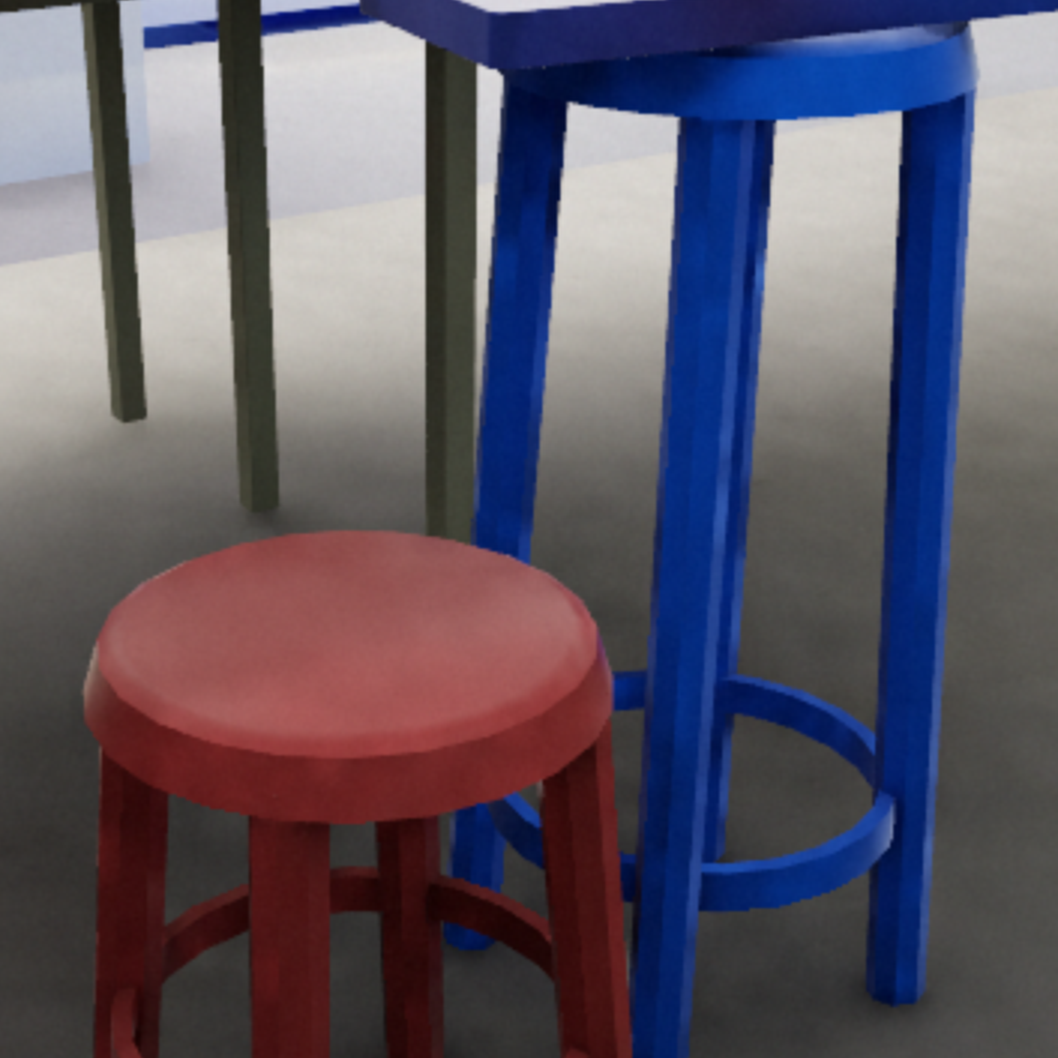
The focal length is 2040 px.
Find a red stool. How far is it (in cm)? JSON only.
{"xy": [511, 693], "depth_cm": 105.5}
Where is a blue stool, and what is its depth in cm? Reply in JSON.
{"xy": [876, 70], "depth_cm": 115.9}
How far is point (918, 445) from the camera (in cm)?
134.2
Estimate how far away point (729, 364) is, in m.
1.220
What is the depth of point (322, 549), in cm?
122.1
